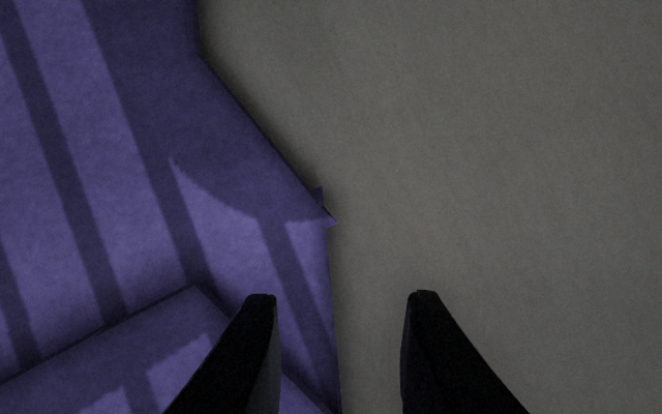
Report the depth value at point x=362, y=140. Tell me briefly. The depth at point x=362, y=140 is 12.8 centimeters.
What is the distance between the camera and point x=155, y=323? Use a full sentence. Relative to the camera, point x=155, y=323 sits at a depth of 11.3 centimeters.
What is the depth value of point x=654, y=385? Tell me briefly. The distance from the camera to point x=654, y=385 is 12.4 centimeters.
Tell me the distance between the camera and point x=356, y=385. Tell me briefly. The depth at point x=356, y=385 is 12.2 centimeters.
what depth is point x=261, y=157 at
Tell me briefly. The z-distance from the camera to point x=261, y=157 is 12.1 centimeters.
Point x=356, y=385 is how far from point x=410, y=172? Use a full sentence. Measured in 3D, the distance from point x=410, y=172 to point x=356, y=385 is 6.8 centimeters.
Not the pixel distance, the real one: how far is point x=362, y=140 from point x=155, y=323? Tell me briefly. The Euclidean distance from point x=362, y=140 to point x=155, y=323 measures 8.2 centimeters.
